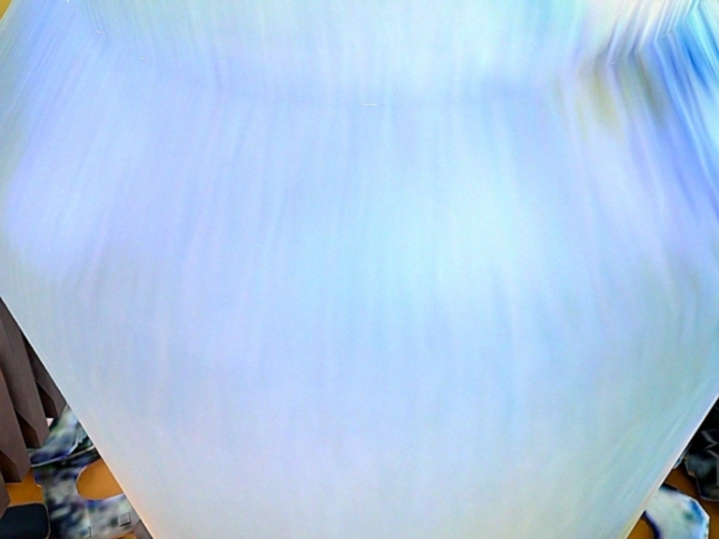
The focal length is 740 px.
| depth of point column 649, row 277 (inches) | 1.4 |
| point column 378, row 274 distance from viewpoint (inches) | 1.3 |
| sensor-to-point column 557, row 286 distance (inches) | 1.4 |
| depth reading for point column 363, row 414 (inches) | 1.4 |
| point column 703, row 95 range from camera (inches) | 1.5 |
